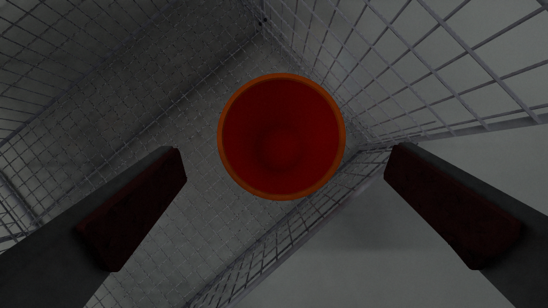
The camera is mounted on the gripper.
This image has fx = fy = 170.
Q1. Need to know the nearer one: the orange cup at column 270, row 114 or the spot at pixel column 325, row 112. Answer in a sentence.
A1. The spot at pixel column 325, row 112 sits closer.

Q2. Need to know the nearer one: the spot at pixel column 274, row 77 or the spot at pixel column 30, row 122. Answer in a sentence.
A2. The spot at pixel column 274, row 77 sits closer.

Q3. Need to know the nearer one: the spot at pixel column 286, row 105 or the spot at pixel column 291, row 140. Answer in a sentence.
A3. The spot at pixel column 286, row 105 sits closer.

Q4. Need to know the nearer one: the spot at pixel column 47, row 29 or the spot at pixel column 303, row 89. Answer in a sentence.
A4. The spot at pixel column 303, row 89 sits closer.

